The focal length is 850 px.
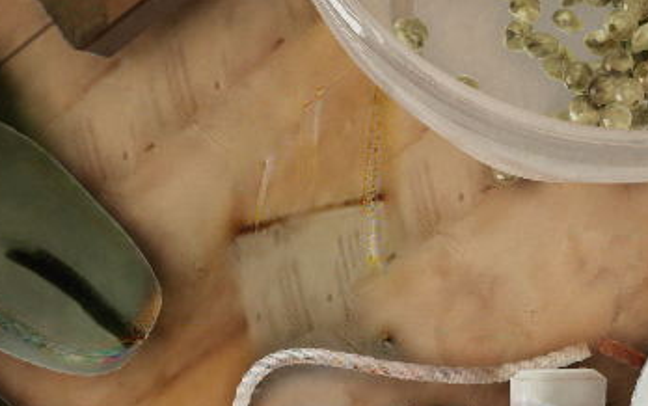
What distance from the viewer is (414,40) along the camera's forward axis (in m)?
0.303

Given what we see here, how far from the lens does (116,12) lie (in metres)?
0.297

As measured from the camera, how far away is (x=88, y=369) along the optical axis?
315 mm

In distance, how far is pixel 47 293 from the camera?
0.312 metres

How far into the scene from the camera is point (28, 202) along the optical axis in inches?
12.53

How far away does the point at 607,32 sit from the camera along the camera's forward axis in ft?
0.921

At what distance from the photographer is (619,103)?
0.282 meters

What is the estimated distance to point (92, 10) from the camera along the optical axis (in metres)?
0.299
